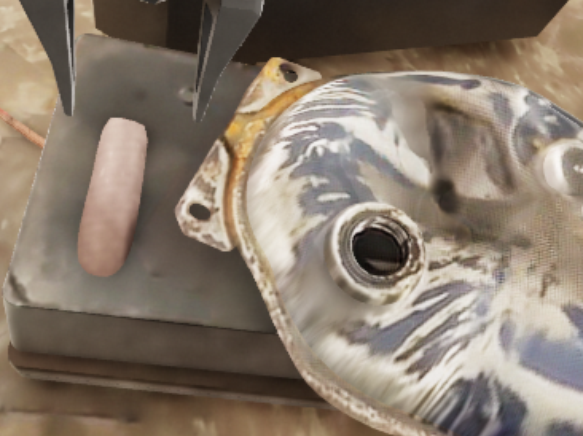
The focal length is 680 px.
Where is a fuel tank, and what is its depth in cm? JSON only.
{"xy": [419, 207], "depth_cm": 45.7}
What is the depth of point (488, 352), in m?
0.416
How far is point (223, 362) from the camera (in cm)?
56.5
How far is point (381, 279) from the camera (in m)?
0.406
